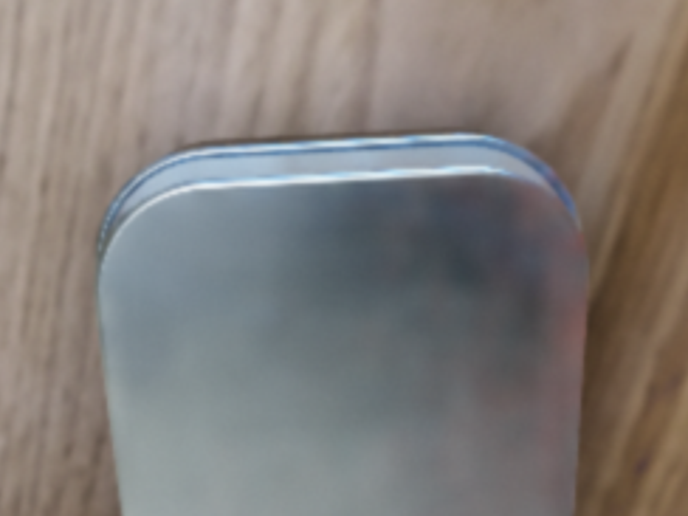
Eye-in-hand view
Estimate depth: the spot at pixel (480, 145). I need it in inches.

5.5 inches

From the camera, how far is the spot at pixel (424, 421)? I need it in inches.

5.6 inches

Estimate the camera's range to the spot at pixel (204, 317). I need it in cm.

13.7 centimetres

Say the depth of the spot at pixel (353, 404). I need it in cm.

14.2 centimetres

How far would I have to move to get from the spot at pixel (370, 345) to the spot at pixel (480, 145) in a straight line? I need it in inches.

1.1 inches

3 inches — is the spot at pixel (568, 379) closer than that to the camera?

no

